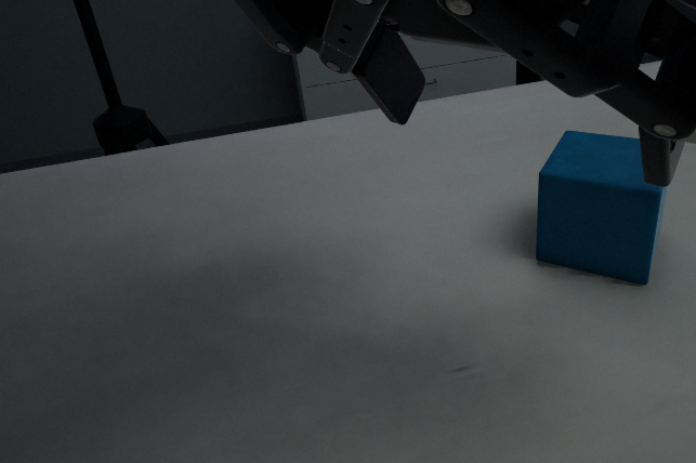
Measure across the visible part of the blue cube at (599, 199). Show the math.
Actual size ≈ 6.7 cm
Endpoints: (588, 272), (610, 135)
Apparent size = √((610 - 588)² + (272 - 135)²) = 139 px
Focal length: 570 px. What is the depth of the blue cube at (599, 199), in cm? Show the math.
Distance from the camera = focal length · actual size / apparent size = 570 · 6.7 / 139 = 27.5 cm
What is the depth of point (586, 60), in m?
0.117
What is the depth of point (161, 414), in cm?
21.6
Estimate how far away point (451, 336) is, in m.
0.237
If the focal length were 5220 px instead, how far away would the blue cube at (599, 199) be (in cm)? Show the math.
Distance from the camera = focal length · actual size / apparent size = 5220 · 6.7 / 139 = 251.6 cm
